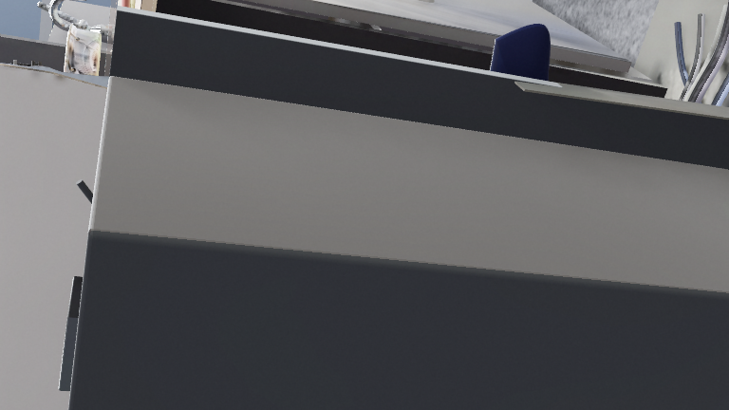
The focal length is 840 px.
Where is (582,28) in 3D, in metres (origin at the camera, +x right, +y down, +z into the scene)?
(0.260, -0.210, 1.007)

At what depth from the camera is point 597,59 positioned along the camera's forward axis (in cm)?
84.1

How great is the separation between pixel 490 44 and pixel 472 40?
0.062ft

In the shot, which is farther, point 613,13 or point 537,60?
point 613,13

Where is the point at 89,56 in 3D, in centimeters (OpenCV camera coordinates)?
(-27.5, -14.9, 84.5)

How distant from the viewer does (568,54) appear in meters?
0.832

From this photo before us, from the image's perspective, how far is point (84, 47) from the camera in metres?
0.846

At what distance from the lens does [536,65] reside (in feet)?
1.910

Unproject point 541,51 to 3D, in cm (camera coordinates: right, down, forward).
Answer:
(12.1, -10.5, 57.9)

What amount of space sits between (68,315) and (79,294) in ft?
0.079

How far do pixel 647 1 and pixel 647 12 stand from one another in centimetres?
1.3

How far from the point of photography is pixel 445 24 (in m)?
0.802

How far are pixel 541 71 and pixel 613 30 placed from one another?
40.2cm

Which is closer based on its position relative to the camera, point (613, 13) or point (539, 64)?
point (539, 64)

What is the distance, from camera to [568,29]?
3.085 ft

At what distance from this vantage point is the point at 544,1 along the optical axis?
110.5 centimetres

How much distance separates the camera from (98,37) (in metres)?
0.862

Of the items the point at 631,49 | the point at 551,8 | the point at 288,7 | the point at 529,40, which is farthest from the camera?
the point at 551,8

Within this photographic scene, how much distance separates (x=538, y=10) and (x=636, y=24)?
0.146 metres

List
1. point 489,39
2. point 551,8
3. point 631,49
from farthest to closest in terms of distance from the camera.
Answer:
point 551,8
point 631,49
point 489,39

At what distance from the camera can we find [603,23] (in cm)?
96.5

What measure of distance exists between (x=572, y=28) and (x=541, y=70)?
39.9 cm

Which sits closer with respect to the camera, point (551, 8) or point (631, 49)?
point (631, 49)
